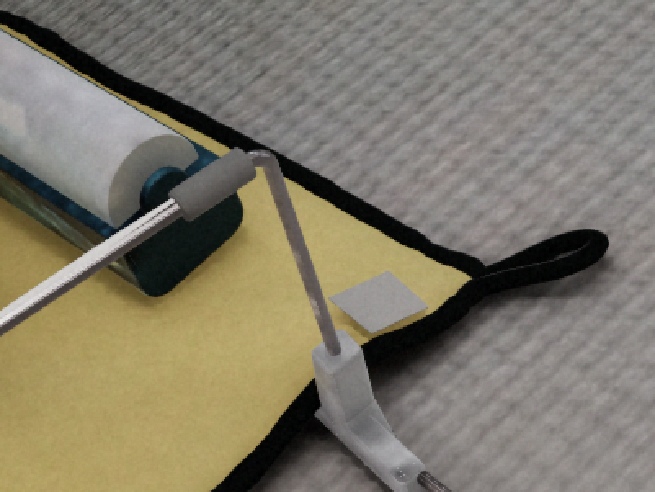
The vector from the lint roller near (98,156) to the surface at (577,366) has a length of 6.2 inches.
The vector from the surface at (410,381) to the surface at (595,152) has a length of 4.1 inches.
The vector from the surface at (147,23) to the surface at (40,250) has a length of 4.7 inches.
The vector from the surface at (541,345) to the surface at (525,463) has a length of 1.7 inches.
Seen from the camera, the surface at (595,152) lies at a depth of 24.6 inches.
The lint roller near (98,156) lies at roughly 23.7 inches from the camera.
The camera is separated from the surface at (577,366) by 22.2 inches.
